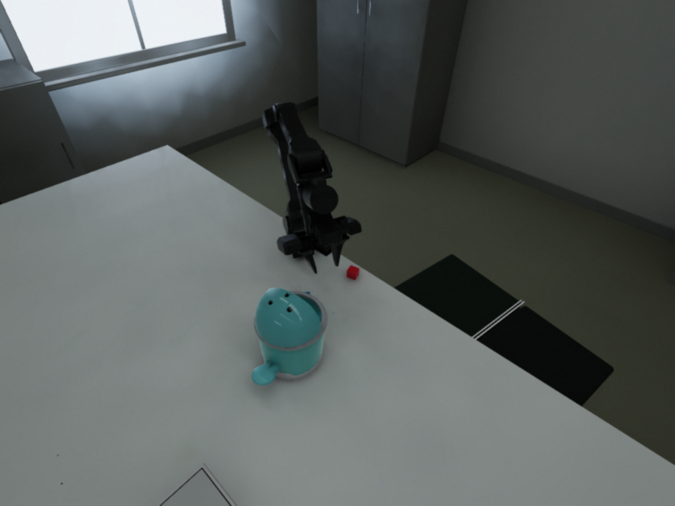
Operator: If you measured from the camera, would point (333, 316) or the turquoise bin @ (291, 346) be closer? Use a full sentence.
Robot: Of the turquoise bin @ (291, 346) and point (333, 316), the one nearer the lens is the turquoise bin @ (291, 346).
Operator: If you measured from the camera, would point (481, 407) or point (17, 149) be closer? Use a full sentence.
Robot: Of point (17, 149) and point (481, 407), the one nearer the lens is point (481, 407).
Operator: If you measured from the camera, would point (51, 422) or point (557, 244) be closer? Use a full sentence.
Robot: Of point (557, 244) and point (51, 422), the one nearer the lens is point (51, 422).
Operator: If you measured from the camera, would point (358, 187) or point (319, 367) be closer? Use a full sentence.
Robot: Of point (319, 367) and point (358, 187), the one nearer the lens is point (319, 367).
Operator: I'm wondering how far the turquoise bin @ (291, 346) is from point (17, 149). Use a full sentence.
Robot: The segment joining point (17, 149) and the turquoise bin @ (291, 346) has a length of 75.5in.
